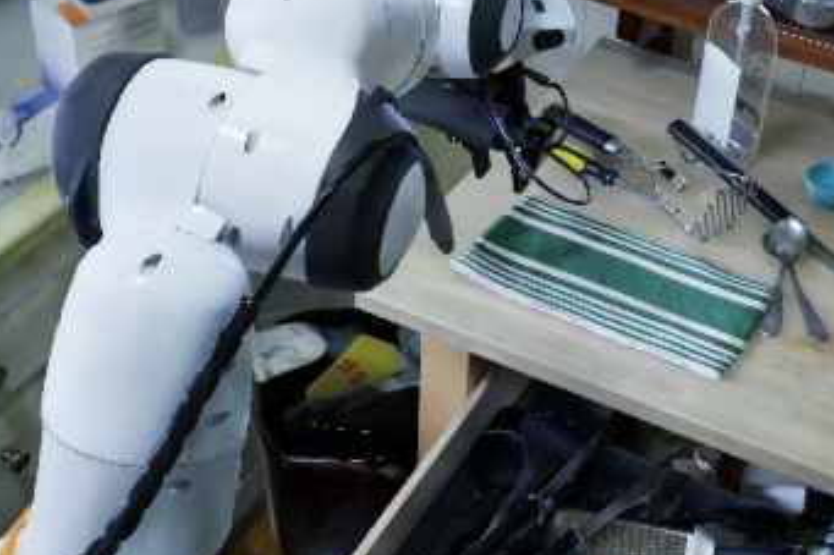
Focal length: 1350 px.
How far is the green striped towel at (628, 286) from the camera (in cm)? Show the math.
Real size ≈ 31.9 cm
Edge pixels: (486, 229), (750, 335)
Apparent size = sqrt((750 - 486)^2 + (335 - 229)^2) = 284 px
Depth = focal length * real size / apparent size = 1350 * 31.9 / 284 = 151.6 cm
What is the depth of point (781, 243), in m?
1.523
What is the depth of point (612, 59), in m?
1.876
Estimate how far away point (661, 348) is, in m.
1.395
